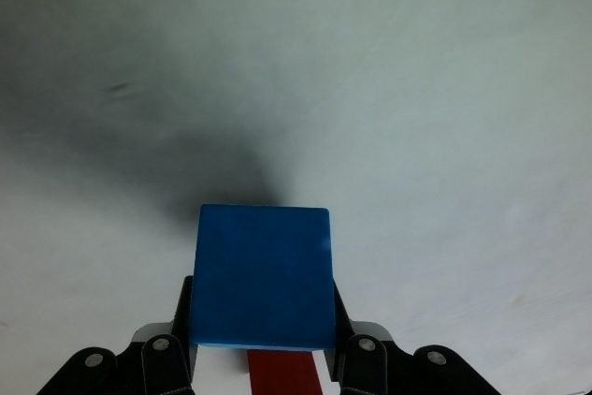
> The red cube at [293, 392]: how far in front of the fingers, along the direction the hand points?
About 56 mm, forward only.
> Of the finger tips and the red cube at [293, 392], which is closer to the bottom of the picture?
The red cube at [293, 392] is closer to the bottom edge than the finger tips.
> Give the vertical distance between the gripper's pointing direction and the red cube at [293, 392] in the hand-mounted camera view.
That's 124 mm down, gripper frame.
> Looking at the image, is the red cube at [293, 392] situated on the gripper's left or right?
Looks like right.
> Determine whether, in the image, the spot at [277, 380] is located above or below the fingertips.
In the image, the spot at [277, 380] is below the fingertips.
